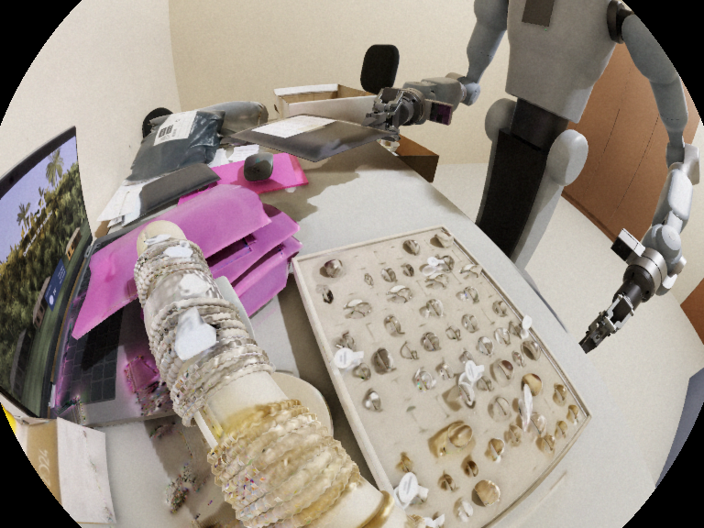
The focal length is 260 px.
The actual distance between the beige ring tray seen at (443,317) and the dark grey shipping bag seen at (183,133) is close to 0.64 meters.
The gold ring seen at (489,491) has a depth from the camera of 0.11 meters.
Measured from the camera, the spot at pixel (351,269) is 0.26 meters away.
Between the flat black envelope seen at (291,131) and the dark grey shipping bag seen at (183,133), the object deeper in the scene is the dark grey shipping bag.
